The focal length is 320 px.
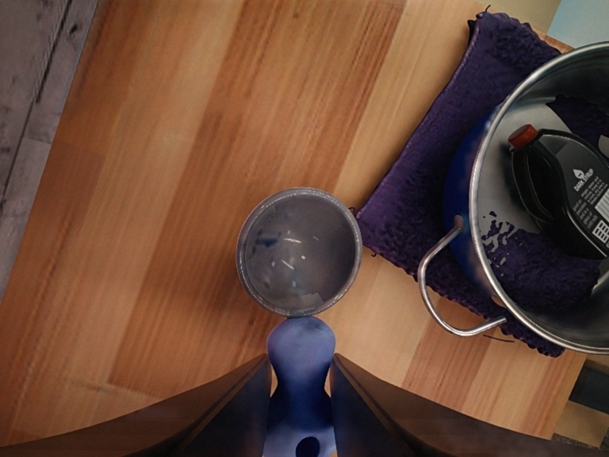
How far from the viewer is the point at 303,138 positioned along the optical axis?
0.127m

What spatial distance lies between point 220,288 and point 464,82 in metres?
0.123

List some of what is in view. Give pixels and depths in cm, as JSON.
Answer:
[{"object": "silver metal pot", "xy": [490, 174], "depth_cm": 12.4}]

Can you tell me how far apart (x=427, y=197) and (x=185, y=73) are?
104mm

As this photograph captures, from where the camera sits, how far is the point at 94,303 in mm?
126

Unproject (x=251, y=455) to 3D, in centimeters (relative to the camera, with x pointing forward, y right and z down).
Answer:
(7.0, -1.2, 4.9)

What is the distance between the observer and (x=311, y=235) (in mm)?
100

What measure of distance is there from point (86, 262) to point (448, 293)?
0.466 feet

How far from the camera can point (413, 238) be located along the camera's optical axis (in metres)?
0.124

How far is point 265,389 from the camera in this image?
86 millimetres

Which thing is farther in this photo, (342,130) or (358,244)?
(342,130)

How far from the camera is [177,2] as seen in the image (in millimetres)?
120

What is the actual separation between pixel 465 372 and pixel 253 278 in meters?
0.109

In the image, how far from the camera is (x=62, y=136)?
0.396 feet

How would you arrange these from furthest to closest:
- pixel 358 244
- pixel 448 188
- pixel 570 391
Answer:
pixel 570 391
pixel 448 188
pixel 358 244

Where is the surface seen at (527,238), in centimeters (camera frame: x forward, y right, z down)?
(12.6, 8.8, 0.4)

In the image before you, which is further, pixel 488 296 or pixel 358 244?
pixel 488 296

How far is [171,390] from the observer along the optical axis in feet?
0.428
